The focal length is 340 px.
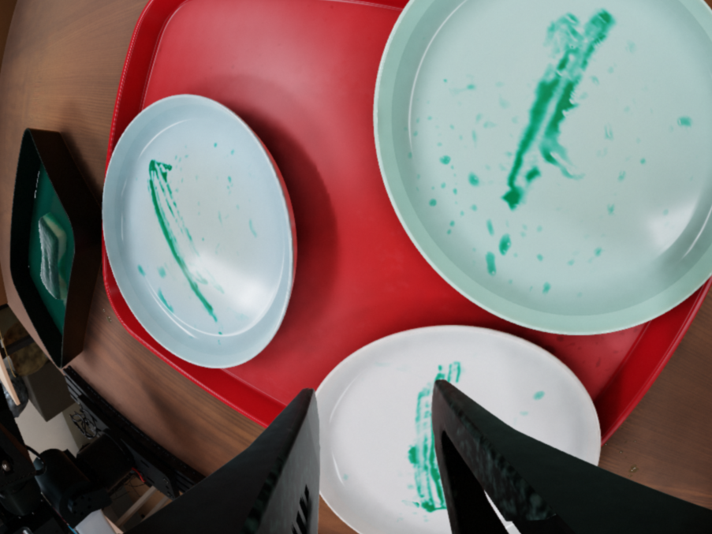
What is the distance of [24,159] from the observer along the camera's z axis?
25.3cm

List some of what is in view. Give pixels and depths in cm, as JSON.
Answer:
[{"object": "green sponge", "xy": [52, 277], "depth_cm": 29.4}, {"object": "pale blue dirty plate", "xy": [219, 210], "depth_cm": 20.6}, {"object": "dark tray", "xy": [38, 183], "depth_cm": 29.0}]

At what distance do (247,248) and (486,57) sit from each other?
169mm

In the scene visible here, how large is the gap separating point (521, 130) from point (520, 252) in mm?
59

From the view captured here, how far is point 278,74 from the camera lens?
0.575 ft

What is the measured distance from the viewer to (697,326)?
13.3cm

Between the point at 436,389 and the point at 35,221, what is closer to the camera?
the point at 436,389

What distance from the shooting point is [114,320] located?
0.304 meters

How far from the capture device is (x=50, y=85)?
262 mm

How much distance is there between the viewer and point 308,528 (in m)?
0.067

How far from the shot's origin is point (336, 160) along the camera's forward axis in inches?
7.06

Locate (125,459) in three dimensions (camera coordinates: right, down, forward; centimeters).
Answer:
(-29.7, 24.2, 32.2)

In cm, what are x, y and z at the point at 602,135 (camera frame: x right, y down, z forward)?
(10.9, -6.0, 11.8)

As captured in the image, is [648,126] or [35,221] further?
[35,221]

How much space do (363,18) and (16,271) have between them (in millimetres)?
563

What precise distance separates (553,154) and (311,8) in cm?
15.3

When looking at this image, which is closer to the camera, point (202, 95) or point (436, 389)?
point (436, 389)

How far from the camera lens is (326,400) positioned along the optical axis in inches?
7.97
